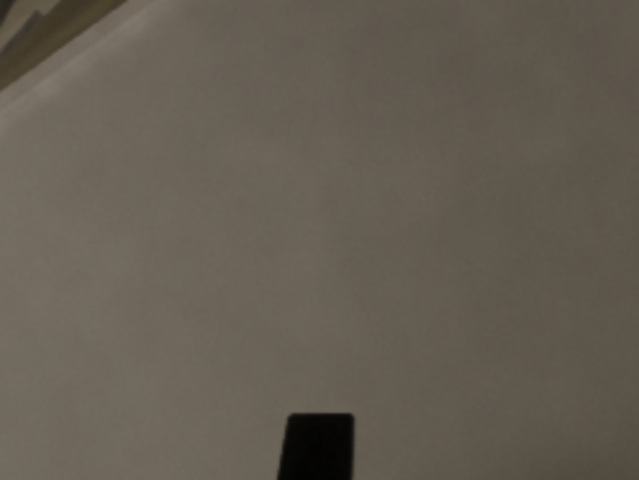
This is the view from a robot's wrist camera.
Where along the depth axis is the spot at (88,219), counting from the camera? 359mm
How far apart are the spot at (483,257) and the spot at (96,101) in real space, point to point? 100mm
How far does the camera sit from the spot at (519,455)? 380mm
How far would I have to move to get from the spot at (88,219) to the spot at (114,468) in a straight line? 69mm
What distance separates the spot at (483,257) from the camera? 359mm
